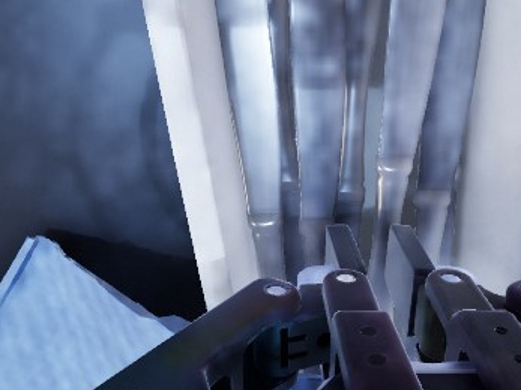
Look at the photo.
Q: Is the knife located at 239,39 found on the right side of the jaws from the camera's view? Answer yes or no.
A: no
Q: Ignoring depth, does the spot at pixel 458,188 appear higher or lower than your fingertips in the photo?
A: higher
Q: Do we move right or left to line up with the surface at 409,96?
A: right
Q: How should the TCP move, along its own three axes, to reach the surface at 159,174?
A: left: 7.3 centimetres, up: 2.2 centimetres, forward: 2.0 centimetres
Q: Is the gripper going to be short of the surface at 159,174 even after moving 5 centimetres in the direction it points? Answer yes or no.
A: no
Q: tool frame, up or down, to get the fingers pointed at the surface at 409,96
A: up
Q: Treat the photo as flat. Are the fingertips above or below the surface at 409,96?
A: below
